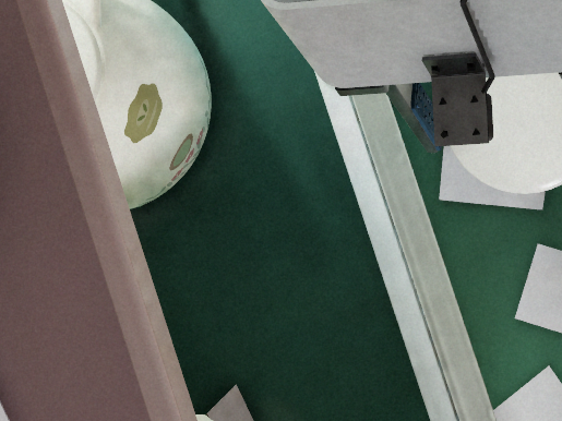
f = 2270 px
What's the distance from my viewpoint to the white pitcher located at 165,119? Measure in mm. Tell me briefly.
Answer:
Roughly 1321mm from the viewpoint.
How far away does the surface at 440,44 sit from the point where this was shot? Measure in mm. Tell me briefly.
Answer:
Roughly 1086mm from the viewpoint.
If you measured from the camera, would the surface at 117,136 or the surface at 469,67 be closer? Tell me briefly.
Answer:
The surface at 469,67 is closer.
what is distance between the surface at 16,29 and the white pitcher located at 165,119
Measure in mm. Tell me briefly.
Answer:
Just about 584mm.
How far is the surface at 469,67 away from the surface at 440,44? Measure in mm. Tell me briefly.
Answer:
Somewhere around 20mm.
What distance is the surface at 282,51 from the camera at? Measure in mm. Tell me briefly.
Answer:
I'd say 1439mm.
how far away is the surface at 129,316 from the camera in this shot
Measure in mm. Tell me briefly.
Answer:
That's 728mm.
